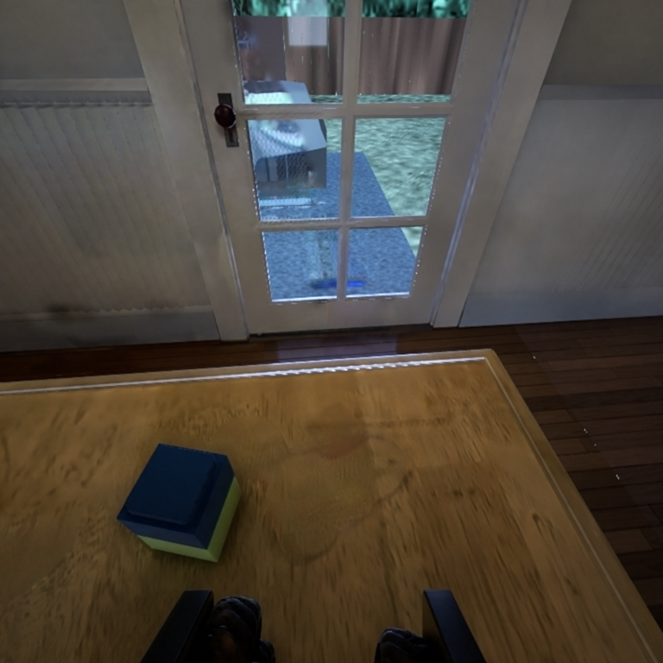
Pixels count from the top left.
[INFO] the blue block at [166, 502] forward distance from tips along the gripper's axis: 4.4 cm.
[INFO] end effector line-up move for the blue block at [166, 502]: Left by 6.0 cm; up by 1.0 cm.
